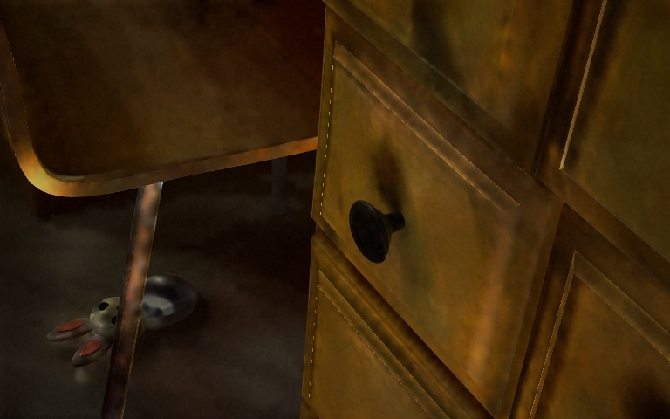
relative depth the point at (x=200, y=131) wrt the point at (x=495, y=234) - 26.4 cm.
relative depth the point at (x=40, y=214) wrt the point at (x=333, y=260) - 57.4 cm.
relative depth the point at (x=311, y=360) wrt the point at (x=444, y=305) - 15.8 cm.
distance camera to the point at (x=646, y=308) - 41.5 cm.
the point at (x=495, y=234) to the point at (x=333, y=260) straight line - 17.4 cm.
